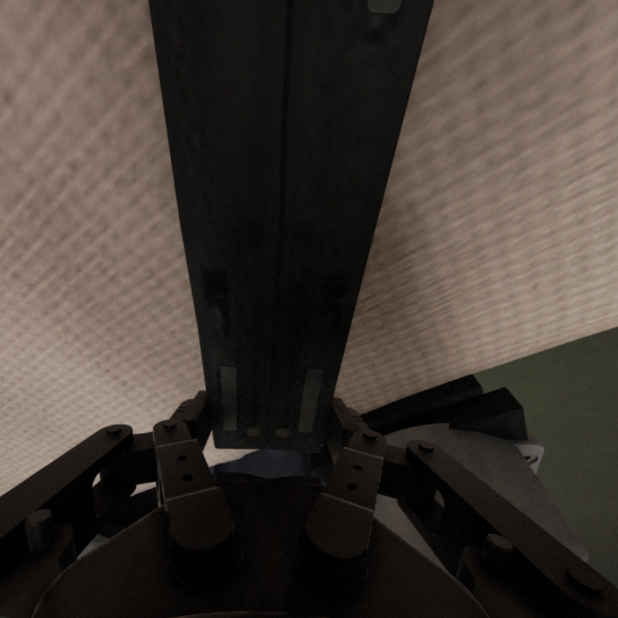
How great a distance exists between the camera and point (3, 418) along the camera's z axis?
20.7 cm

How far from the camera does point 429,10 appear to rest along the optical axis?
0.078 m

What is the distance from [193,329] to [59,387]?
13.5cm

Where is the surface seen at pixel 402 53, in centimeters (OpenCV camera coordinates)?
(1.9, -5.5, 8.0)

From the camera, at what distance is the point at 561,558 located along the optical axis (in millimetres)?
62

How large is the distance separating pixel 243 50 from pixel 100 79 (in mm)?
92

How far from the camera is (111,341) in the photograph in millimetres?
181

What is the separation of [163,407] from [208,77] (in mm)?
223

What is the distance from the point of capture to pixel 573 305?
0.206 m

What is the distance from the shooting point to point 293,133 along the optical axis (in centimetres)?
8.4

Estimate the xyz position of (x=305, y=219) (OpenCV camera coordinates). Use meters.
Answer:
(-0.003, -0.025, 0.094)

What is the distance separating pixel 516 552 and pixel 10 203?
23.9 cm

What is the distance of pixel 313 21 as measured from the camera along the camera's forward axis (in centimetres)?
7.5

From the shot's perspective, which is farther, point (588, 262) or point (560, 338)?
point (560, 338)

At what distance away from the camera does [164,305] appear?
0.173 meters

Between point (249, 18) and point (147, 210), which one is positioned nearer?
point (249, 18)

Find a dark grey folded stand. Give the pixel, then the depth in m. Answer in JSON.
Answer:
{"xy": [273, 96], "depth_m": 0.080}

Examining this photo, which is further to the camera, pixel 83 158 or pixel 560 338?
pixel 560 338
